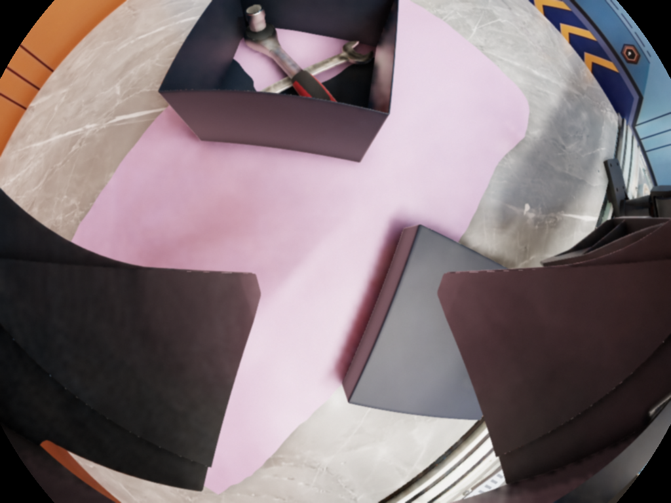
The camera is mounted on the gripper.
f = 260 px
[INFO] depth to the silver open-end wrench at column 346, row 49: 18 cm
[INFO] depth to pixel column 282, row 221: 18 cm
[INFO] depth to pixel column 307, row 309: 18 cm
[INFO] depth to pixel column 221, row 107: 12 cm
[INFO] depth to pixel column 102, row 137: 16 cm
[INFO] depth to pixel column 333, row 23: 16 cm
